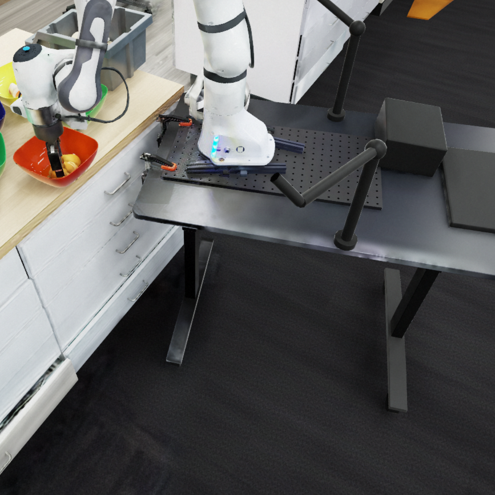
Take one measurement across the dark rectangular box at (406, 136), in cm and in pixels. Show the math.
Actual size: about 21.1 cm
Edge pixels: (375, 131), (446, 143)
Apparent size = sqrt((446 - 375)^2 + (143 - 131)^2) = 72 px
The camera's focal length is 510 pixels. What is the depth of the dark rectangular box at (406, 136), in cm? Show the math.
Distance = focal length * actual size / apparent size = 510 * 21.1 / 72 = 149.5 cm
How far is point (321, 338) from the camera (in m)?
2.072
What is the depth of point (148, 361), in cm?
202.4
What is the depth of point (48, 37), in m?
1.686
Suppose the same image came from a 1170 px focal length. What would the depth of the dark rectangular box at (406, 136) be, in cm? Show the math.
Distance = focal length * actual size / apparent size = 1170 * 21.1 / 72 = 342.9 cm
